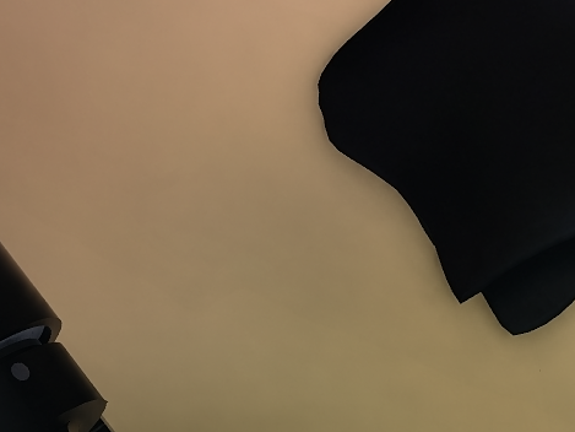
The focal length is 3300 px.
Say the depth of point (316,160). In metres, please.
1.73 m.

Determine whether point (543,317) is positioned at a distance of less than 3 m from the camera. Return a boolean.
True

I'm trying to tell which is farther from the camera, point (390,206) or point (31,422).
Point (390,206).

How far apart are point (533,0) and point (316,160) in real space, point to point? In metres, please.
0.14 m.

